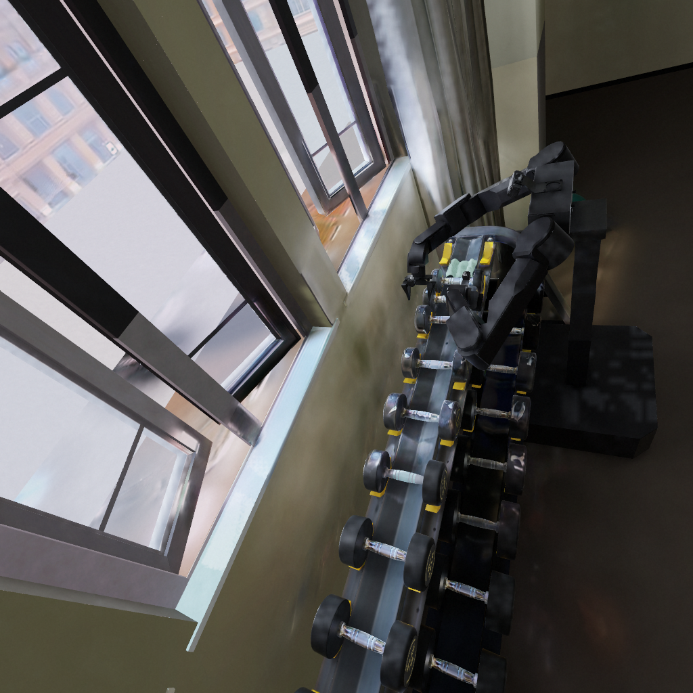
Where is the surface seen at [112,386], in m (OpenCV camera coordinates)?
(-0.635, 0.107, 1.083)

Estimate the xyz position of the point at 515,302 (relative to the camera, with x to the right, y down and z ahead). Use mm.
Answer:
(476, -123, 1129)

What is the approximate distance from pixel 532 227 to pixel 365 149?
3.934 feet

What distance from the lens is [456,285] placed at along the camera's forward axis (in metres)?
1.40

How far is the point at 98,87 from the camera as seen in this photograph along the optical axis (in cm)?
87.9

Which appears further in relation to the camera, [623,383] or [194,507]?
[623,383]

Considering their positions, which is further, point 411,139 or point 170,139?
point 411,139

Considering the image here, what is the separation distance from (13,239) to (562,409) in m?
2.02

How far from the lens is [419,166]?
6.729ft

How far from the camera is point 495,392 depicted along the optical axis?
6.155 feet

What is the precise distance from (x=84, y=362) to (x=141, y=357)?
0.18m

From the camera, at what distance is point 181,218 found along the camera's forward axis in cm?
111.4

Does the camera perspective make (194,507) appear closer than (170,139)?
No

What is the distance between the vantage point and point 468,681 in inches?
48.74

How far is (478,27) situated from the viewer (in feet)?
6.02

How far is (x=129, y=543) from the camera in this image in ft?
3.44

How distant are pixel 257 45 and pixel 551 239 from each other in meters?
1.34
